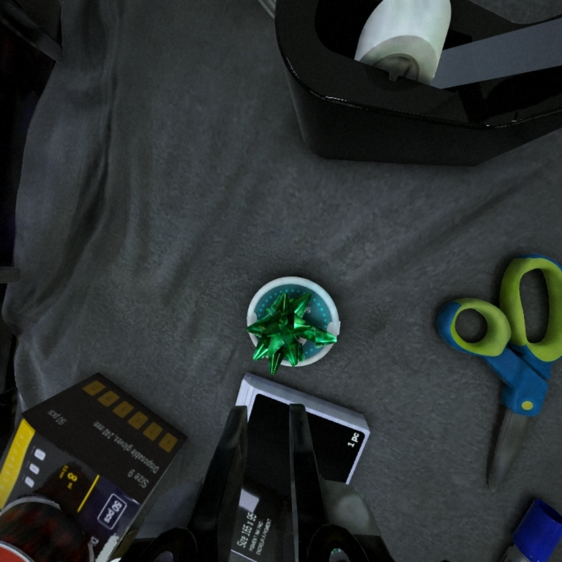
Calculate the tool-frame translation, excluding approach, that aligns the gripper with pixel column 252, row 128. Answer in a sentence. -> Aligning the claw with pixel column 252, row 128 in the end effector's frame takes 19 millimetres left and 194 millimetres up.
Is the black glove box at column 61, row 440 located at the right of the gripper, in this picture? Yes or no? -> No.
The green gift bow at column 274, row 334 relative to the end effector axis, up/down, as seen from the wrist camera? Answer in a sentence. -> In the tool frame, the up-or-down offset from the tool line to the green gift bow at column 274, row 334 is 27 millimetres up.
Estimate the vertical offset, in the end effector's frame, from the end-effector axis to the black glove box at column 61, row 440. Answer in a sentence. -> The TCP, moving up or down in the gripper's own frame to center on the black glove box at column 61, row 440, needs to go 73 millimetres down.
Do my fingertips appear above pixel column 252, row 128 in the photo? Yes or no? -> No.
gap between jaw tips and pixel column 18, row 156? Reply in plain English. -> Straight-line range from the fingertips to pixel column 18, row 156: 355 millimetres.
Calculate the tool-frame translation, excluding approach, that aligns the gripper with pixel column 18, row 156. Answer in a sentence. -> The alignment correction needed for pixel column 18, row 156 in the gripper's frame is 274 millimetres left and 194 millimetres up.
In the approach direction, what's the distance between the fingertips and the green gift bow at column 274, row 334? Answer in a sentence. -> Along where the gripper points, the separation between its tips and the green gift bow at column 274, row 334 is 43 millimetres.
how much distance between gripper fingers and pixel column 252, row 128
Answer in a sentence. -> From the fingertips, the distance to pixel column 252, row 128 comes to 210 millimetres.
